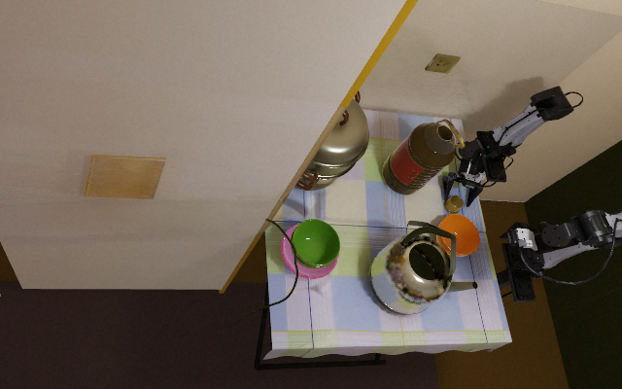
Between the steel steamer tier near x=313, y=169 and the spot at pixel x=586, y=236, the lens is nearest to the spot at pixel x=586, y=236.
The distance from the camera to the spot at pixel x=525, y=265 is 1.59 m.
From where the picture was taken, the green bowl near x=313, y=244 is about 1.80 m away.
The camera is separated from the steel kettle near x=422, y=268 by 1.93 m.
